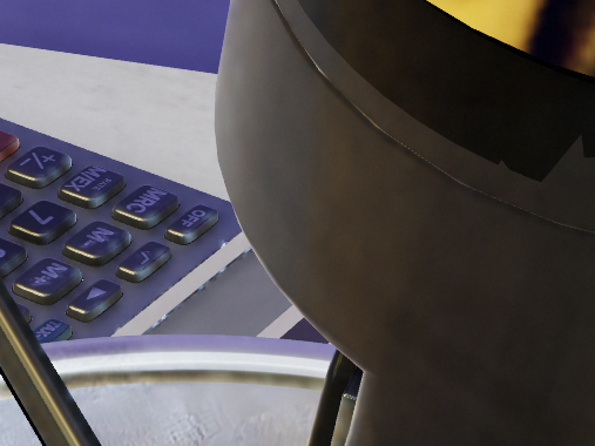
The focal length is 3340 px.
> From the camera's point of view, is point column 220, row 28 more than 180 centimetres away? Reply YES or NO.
NO.
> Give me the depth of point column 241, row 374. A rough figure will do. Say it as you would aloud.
Forty-nine centimetres.
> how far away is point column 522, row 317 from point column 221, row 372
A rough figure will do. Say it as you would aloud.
Twenty centimetres.
